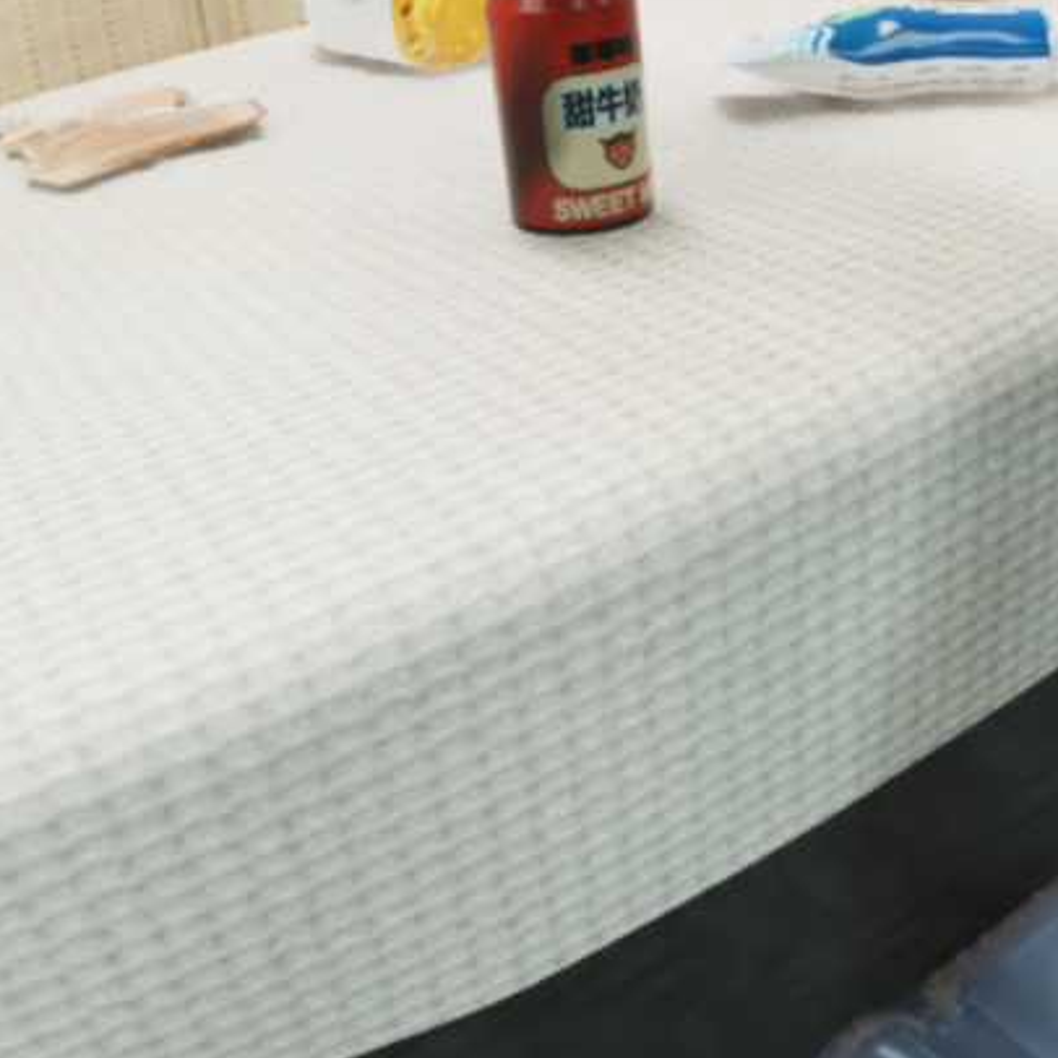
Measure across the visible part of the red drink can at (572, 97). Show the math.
Physical size ≈ 5.1 cm
Endpoints: (495, 105), (645, 90)
Size in pixels = √((645 − 495)² + (105 − 90)²) = 151 px
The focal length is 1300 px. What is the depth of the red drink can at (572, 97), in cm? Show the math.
Distance from the camera = focal length × physical size / size in pixels = 1300 × 5.1 / 151 = 43.9 cm
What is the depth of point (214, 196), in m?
0.548
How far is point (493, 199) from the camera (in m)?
0.486
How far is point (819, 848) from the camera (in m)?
1.086
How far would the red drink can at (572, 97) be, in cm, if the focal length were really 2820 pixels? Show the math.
Distance from the camera = focal length × physical size / size in pixels = 2820 × 5.1 / 151 = 95.2 cm
